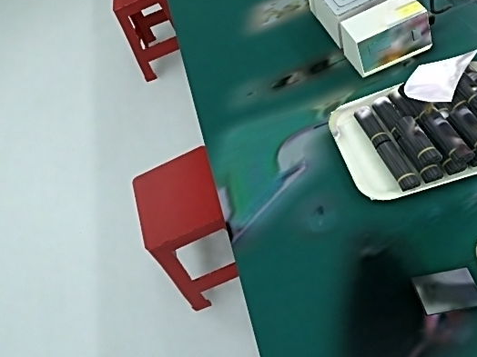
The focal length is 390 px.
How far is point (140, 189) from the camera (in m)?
1.298
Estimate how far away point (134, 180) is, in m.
1.332
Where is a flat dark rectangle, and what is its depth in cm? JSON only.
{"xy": [446, 300], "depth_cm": 52.4}
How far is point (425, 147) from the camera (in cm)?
60.7
